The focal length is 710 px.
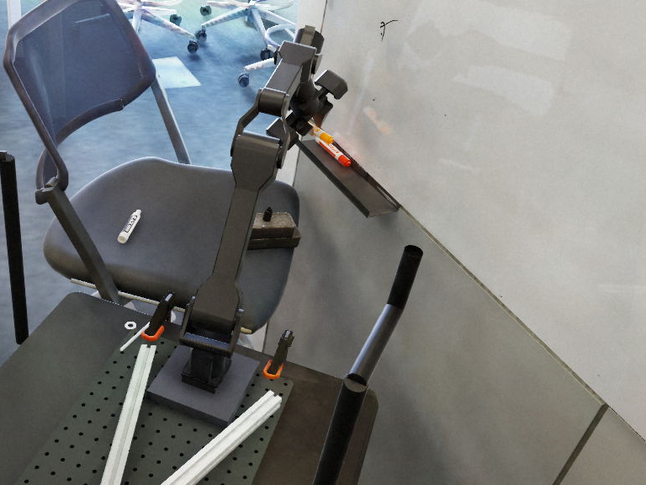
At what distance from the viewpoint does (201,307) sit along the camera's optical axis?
1.083 m

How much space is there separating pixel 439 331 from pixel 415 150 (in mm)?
360

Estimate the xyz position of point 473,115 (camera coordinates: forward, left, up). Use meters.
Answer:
(1.225, -0.258, 0.217)

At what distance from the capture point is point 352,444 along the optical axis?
1160mm

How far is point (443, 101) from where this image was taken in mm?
1282

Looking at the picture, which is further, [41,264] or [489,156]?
[41,264]

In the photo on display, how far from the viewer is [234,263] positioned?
109.5 cm

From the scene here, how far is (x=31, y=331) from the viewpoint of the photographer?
218.8 centimetres

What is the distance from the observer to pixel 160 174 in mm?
1663

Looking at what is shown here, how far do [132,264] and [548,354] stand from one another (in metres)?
0.787

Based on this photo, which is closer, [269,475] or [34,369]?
[269,475]

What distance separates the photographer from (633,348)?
1.040 meters

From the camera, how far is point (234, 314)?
1082mm

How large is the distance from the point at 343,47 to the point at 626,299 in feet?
2.603

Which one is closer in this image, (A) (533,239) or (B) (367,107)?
(A) (533,239)

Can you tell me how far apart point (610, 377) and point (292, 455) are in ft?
1.642

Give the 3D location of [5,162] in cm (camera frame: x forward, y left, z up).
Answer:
(100.5, 45.5, 11.4)
